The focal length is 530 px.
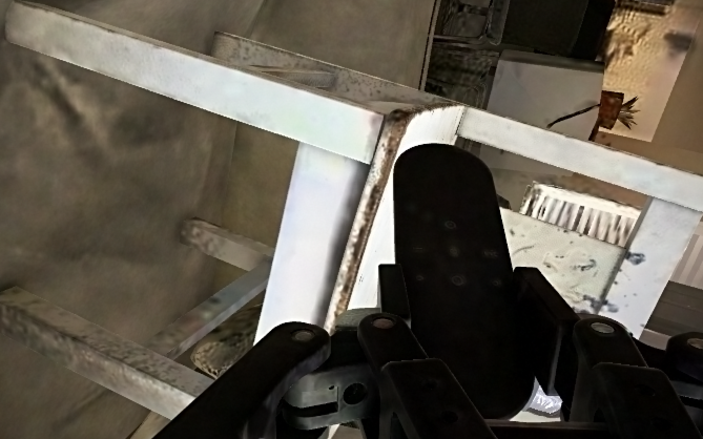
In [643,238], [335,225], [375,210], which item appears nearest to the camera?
[375,210]

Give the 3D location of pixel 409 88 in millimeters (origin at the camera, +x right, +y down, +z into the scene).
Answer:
(59, -134, 540)

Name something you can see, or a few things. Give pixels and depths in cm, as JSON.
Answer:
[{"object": "white chair", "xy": [339, 160], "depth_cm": 31.1}]

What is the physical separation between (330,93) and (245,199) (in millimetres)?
500

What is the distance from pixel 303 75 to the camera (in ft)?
1.580

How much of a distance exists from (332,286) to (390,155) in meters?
0.093

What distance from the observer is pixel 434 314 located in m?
0.156

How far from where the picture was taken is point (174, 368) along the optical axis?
0.402 metres

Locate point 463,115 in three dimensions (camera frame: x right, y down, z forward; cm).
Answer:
(11.2, -10.4, 53.0)

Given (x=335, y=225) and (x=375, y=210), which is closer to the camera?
(x=375, y=210)

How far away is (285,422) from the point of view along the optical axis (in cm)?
12.2

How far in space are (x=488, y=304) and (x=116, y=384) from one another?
340 mm

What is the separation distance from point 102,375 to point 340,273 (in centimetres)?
22.2

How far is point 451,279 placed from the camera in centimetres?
16.5

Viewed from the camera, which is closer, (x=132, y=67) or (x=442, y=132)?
(x=132, y=67)

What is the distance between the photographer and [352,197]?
314 millimetres

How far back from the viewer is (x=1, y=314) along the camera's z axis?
42.1cm

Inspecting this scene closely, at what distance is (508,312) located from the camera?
159mm
